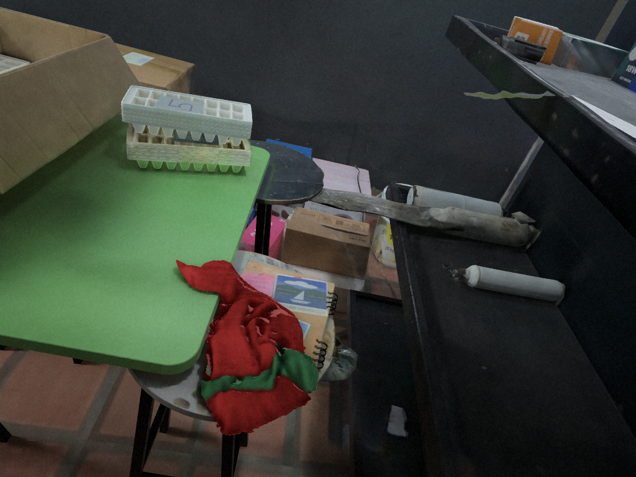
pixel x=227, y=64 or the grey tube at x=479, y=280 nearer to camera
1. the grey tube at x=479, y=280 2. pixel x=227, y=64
1
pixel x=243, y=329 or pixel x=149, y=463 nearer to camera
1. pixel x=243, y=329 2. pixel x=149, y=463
1
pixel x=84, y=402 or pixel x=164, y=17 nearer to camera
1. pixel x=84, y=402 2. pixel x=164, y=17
1
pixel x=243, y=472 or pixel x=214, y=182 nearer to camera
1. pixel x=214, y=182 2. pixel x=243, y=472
1
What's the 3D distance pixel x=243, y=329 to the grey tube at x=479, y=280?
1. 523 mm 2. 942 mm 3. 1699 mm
1
